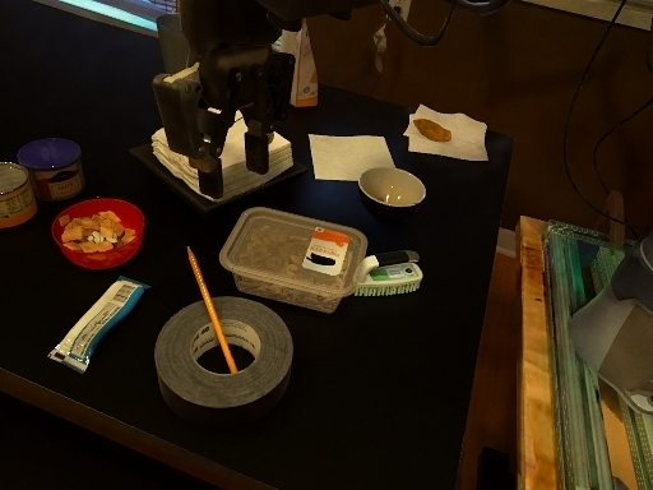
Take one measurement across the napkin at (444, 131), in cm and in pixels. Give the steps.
Actual size ≈ 17.4 cm
Opposite edges: (408, 126), (484, 138)
Size in the image = sqrt((484 - 408)^2 + (138 - 126)^2) = 77 px
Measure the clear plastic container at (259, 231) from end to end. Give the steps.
Actual size ≈ 18.8 cm
Opposite edges: (225, 242), (360, 275)
Size in the image = sqrt((360 - 225)^2 + (275 - 242)^2) = 139 px
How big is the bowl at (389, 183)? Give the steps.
Actual size ≈ 11.5 cm
Opposite edges: (358, 195), (425, 195)
Size in the image = 425 - 358 = 67 px
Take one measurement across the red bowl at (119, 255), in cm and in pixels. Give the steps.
Actual size ≈ 12.2 cm
Opposite edges: (52, 234), (142, 234)
Size in the image = 142 - 52 = 90 px
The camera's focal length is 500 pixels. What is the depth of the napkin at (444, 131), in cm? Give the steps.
Distance from the camera = focal length * actual size / size in the image = 500 * 17.4 / 77 = 113.0 cm
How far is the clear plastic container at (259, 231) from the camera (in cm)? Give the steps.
Distance from the camera = focal length * actual size / size in the image = 500 * 18.8 / 139 = 67.6 cm
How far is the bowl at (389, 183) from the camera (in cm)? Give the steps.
Distance from the camera = focal length * actual size / size in the image = 500 * 11.5 / 67 = 85.8 cm
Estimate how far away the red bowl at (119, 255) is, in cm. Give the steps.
Distance from the camera = focal length * actual size / size in the image = 500 * 12.2 / 90 = 67.8 cm
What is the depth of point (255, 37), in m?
0.356
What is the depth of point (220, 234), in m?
0.792
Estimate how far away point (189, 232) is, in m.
0.785
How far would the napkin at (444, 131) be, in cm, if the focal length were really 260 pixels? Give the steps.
Distance from the camera = focal length * actual size / size in the image = 260 * 17.4 / 77 = 58.8 cm
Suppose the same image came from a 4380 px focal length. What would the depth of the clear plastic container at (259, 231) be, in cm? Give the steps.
Distance from the camera = focal length * actual size / size in the image = 4380 * 18.8 / 139 = 592.4 cm
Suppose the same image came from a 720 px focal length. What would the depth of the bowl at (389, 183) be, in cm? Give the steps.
Distance from the camera = focal length * actual size / size in the image = 720 * 11.5 / 67 = 123.6 cm
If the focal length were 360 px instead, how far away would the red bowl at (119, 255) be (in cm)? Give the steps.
Distance from the camera = focal length * actual size / size in the image = 360 * 12.2 / 90 = 48.8 cm
